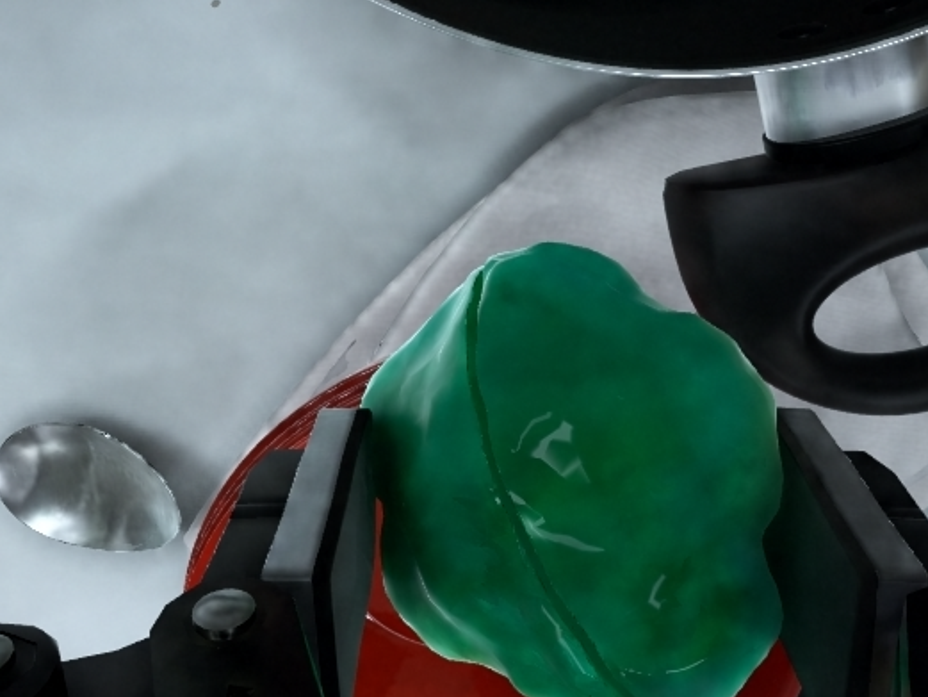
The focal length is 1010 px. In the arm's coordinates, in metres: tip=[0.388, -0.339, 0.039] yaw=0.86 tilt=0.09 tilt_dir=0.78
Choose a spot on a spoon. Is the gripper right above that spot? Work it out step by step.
Spoon: at (127, 494)
Where the gripper would land: (542, 411)
Error right in the picture ≈ -0.102 m
Error up in the picture ≈ -0.097 m
Picture right, in the arm's axes = (cos(yaw), sin(yaw)) = (cos(0.86), sin(0.86)) = (0.652, 0.758)
Picture up, in the arm's axes = (-sin(yaw), cos(yaw)) = (-0.758, 0.652)
Move = error right × picture right + error up × picture up = -0.102 × (0.652, 0.758) + (-0.097) × (-0.758, 0.652) = (0.007, -0.141) m
New position = tip + move = (0.388, -0.339) + (0.007, -0.141) = (0.395, -0.480) m
Length of the move = √(0.007² + (-0.141)²) = 0.141 m
Lined up (within 0.02 m)? 0.141 ≥ 0.02, so no
